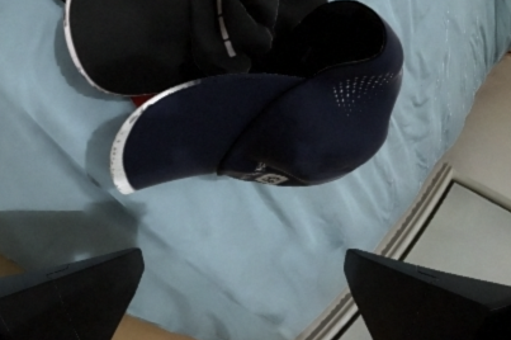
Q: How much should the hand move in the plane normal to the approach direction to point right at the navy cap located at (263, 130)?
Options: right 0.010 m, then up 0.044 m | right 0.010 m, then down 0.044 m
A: right 0.010 m, then up 0.044 m
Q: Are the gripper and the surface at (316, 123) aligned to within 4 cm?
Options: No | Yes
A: No
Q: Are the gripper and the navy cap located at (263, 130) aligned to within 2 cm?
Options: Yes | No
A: No
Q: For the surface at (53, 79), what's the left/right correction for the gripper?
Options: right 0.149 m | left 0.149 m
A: left 0.149 m
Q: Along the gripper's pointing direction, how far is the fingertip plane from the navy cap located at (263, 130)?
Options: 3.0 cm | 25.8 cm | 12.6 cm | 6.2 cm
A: 6.2 cm
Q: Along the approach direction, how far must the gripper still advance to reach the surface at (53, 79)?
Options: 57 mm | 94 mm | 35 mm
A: 94 mm
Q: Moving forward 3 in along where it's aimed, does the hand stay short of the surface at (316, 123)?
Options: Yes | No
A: No
